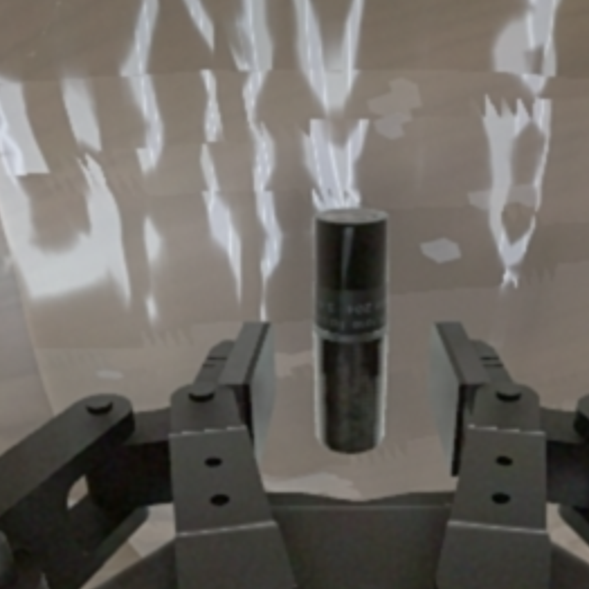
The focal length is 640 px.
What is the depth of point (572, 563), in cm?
7.3
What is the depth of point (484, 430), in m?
0.094
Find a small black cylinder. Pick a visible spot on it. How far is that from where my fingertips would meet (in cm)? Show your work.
Where the fingertips would meet: at (352, 366), depth ≈ 15.6 cm
Small black cylinder: at (363, 295), depth ≈ 14.9 cm
Forward = object depth - fingertip depth = 14.9 - 15.6 = -0.7 cm
Right of the fingertips ≈ 0.2 cm
Down from the fingertips ≈ -1.8 cm
Distance = sqrt(forward^2 + right^2 + down^2) = sqrt((-0.7)^2 + 0.2^2 + (-1.8)^2) = 1.9 cm
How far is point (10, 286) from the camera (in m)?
0.170
